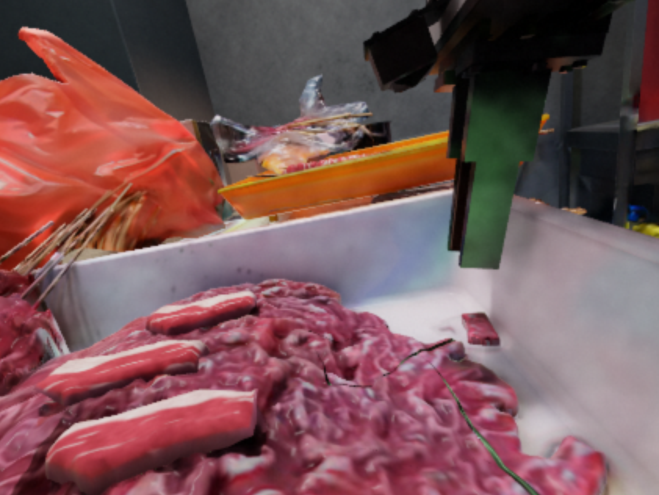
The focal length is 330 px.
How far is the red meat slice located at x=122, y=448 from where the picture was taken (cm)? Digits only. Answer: 8.4
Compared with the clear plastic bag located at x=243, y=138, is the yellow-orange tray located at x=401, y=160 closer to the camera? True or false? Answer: True
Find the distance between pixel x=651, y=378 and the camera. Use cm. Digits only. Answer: 9.7
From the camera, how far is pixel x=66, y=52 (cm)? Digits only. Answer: 47.6
